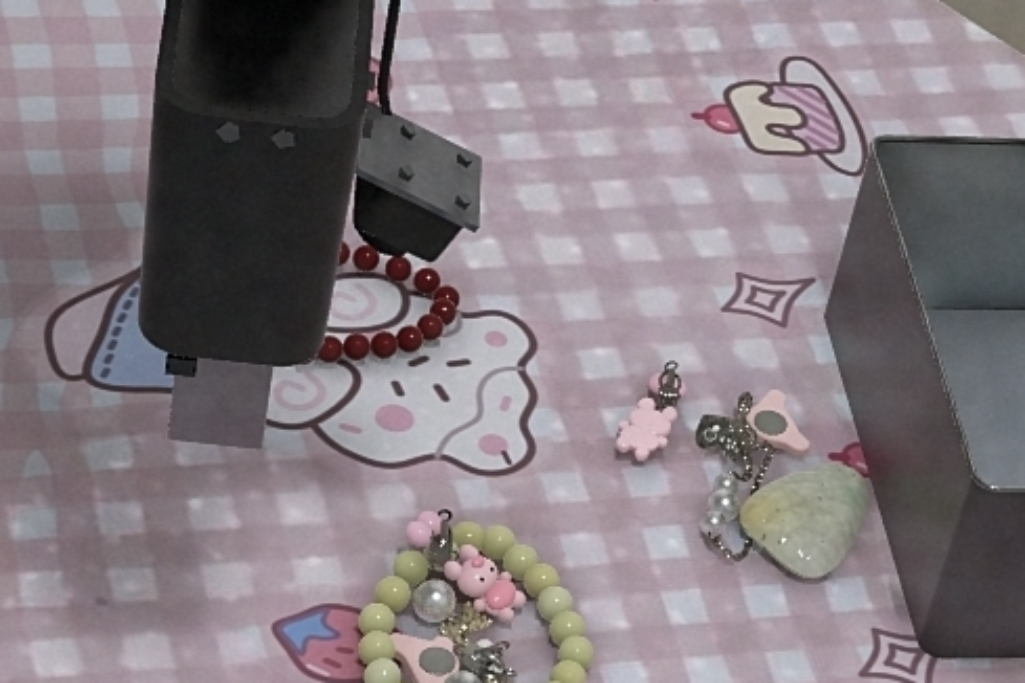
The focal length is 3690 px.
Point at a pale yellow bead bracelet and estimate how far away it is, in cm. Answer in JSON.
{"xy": [512, 554], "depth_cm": 101.1}
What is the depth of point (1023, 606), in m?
1.016
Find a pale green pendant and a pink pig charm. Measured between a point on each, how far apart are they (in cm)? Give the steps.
Pale green pendant: at (808, 547), depth ≈ 103.6 cm
Pink pig charm: at (432, 533), depth ≈ 100.1 cm
Gap in the image plane ≈ 10.2 cm
Depth gap = 103.6 - 100.1 = 3.5 cm
Straight-line distance = √(gap in the image plane² + depth gap²) = √(10.2² + 3.5²) = 10.8 cm
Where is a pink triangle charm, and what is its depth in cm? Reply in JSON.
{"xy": [422, 669], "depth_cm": 97.9}
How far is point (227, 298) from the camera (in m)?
0.826
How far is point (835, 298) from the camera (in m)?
1.109
